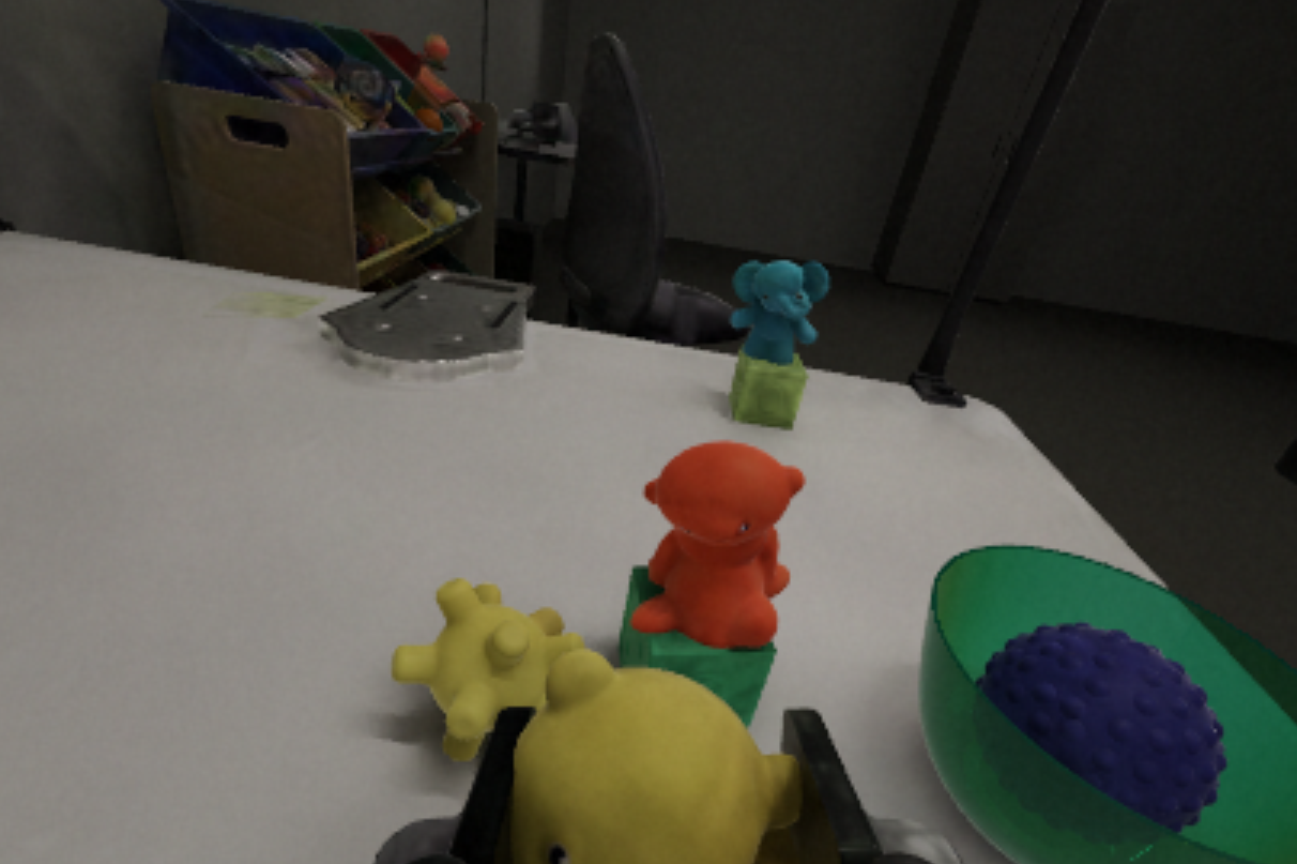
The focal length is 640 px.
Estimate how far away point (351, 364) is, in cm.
55.6
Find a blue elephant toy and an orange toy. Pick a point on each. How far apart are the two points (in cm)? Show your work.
Blue elephant toy: pixel (768, 316), depth ≈ 54.5 cm
Orange toy: pixel (733, 531), depth ≈ 23.7 cm
Gap in the image plane ≈ 17.2 cm
Depth gap = 54.5 - 23.7 = 30.8 cm
Distance = sqrt(gap in the image plane^2 + depth gap^2) = sqrt(17.2^2 + 30.8^2) = 35.3 cm
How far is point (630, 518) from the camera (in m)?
0.42
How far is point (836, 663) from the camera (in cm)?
34.0
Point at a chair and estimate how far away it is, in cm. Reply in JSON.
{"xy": [605, 207], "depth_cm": 152.2}
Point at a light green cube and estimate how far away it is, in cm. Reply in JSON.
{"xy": [772, 383], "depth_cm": 55.6}
